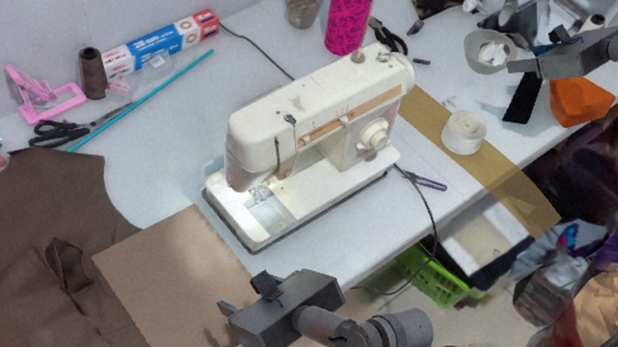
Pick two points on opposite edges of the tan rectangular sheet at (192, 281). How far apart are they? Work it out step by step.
Real size ≈ 22.6 cm
Edges: (134, 321), (234, 254)
Size in the image = √((234 - 134)² + (321 - 254)²) = 120 px
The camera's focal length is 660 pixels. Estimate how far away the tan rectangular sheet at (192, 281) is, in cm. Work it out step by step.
Distance = focal length · real size / size in the image = 660 · 22.6 / 120 = 124.3 cm
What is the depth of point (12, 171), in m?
1.309
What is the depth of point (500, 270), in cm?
185.3
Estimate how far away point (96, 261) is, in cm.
123.8
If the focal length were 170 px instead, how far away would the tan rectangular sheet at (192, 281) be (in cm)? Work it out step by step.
Distance = focal length · real size / size in the image = 170 · 22.6 / 120 = 32.0 cm
